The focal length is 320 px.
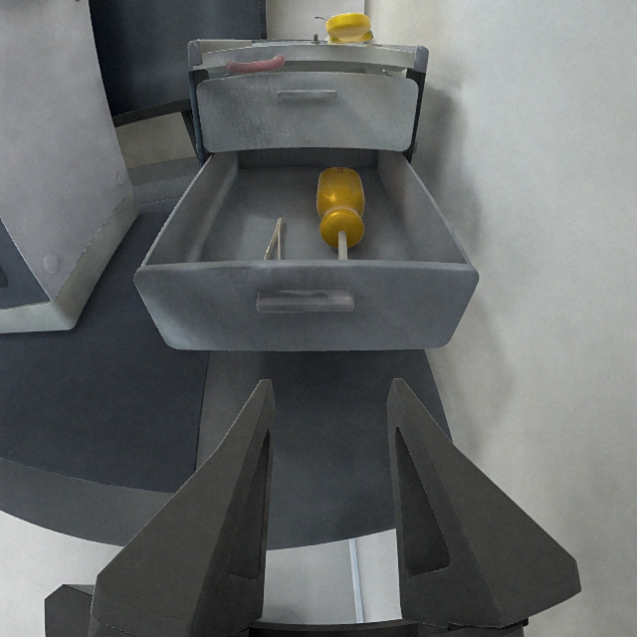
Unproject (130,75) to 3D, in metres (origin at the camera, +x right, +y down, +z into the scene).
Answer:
(-0.219, -0.284, 0.249)

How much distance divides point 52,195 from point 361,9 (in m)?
0.415

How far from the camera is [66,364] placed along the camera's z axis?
0.175 meters

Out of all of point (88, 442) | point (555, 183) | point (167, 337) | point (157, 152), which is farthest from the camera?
point (157, 152)

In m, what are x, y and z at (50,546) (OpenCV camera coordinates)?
(-0.845, 0.719, 0.558)

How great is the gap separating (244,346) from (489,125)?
15.3cm

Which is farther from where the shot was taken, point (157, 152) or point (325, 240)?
point (157, 152)

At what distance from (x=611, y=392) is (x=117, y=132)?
1.933 feet

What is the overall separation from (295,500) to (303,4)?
1.656 feet

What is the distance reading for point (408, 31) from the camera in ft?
0.578

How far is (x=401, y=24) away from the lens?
0.184 m

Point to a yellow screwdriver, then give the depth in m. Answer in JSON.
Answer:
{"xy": [341, 234], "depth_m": 0.148}

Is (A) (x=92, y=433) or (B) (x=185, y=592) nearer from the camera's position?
(B) (x=185, y=592)

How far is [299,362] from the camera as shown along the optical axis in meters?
0.185

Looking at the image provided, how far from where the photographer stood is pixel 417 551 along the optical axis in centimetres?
7.4

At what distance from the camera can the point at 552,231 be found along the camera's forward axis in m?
0.093

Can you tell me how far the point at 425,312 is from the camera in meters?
0.109

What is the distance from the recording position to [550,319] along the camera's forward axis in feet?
0.324
